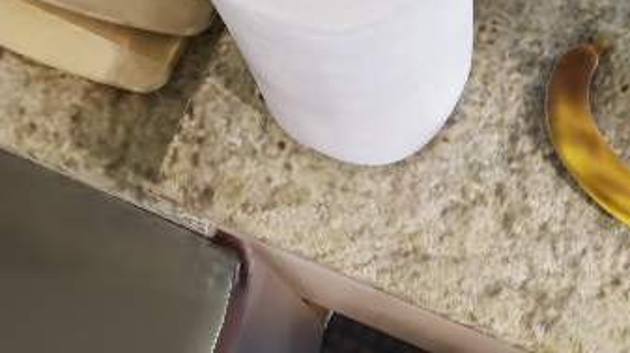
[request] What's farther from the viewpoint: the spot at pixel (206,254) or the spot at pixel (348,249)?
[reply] the spot at pixel (206,254)
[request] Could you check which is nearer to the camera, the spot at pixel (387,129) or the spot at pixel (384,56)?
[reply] the spot at pixel (384,56)
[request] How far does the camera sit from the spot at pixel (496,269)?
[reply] 84.2 centimetres
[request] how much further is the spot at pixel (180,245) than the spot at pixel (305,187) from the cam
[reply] 32.1 centimetres
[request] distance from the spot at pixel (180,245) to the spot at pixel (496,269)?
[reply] 43.5 centimetres
